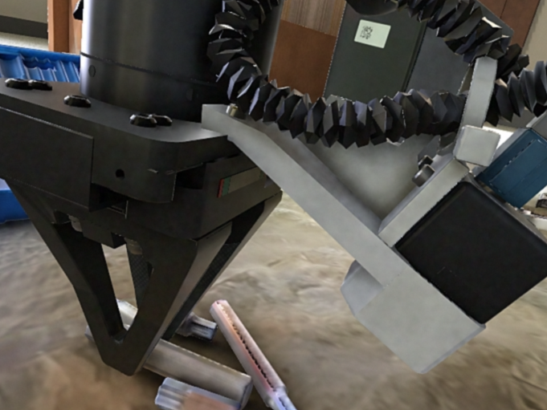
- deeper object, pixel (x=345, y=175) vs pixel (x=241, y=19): pixel (x=345, y=175)
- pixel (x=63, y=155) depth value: 86 millimetres
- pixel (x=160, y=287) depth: 118 millimetres
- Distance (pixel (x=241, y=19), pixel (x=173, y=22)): 19 millimetres
